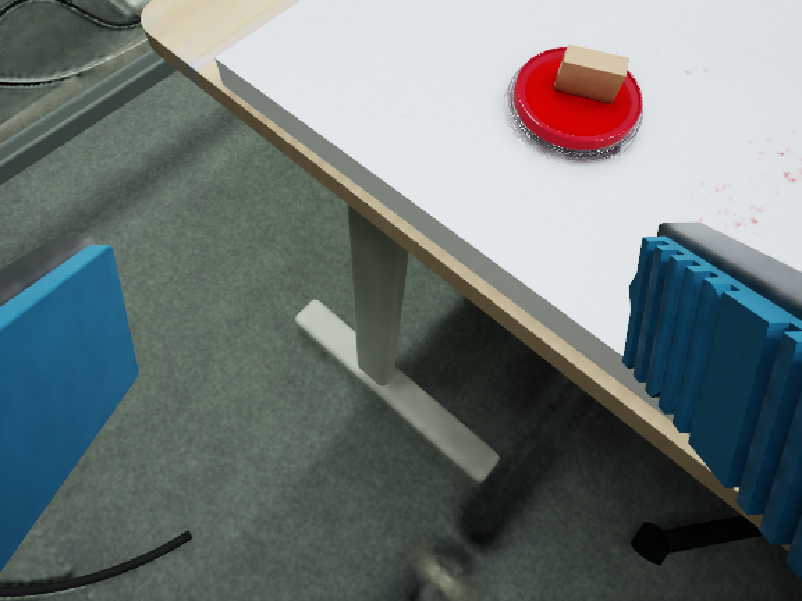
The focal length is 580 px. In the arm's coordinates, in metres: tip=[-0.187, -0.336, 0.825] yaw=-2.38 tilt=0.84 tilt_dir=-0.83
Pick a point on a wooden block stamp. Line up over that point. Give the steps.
Wooden block stamp: at (596, 77)
Going straight down, the gripper lands at: (371, 546)
Gap right in the picture ≈ 0.131 m
Gap up in the picture ≈ 0.212 m
Picture right, in the arm's axes = (cos(yaw), sin(yaw)) = (cos(-2.38), sin(-2.38)) = (-0.724, -0.690)
Picture up, in the arm's axes = (-sin(yaw), cos(yaw)) = (0.690, -0.724)
Move = gap right · picture right + gap up · picture up = 0.131 · (-0.724, -0.690) + 0.212 · (0.690, -0.724) = (0.051, -0.244) m
Goal = tip + move = (-0.187, -0.336) + (0.051, -0.244) = (-0.136, -0.580) m
Length of the move = √(0.051² + (-0.244)²) = 0.249 m
Already lined up (within 0.02 m)? 0.249 ≥ 0.02, so no
